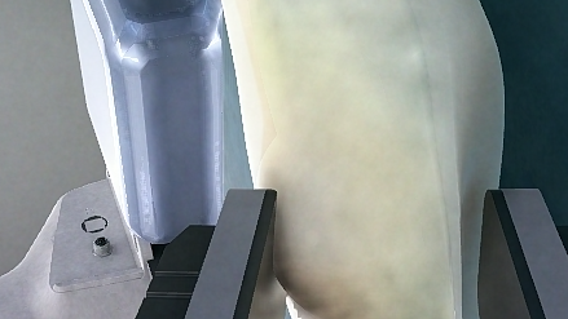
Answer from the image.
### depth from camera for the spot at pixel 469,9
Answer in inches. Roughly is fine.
Approximately 4 inches.

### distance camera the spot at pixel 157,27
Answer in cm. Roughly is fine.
Approximately 55 centimeters.

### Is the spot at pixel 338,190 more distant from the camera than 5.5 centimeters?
Yes.

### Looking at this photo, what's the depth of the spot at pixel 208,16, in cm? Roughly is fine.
Approximately 56 centimeters.

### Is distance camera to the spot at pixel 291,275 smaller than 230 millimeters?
Yes.

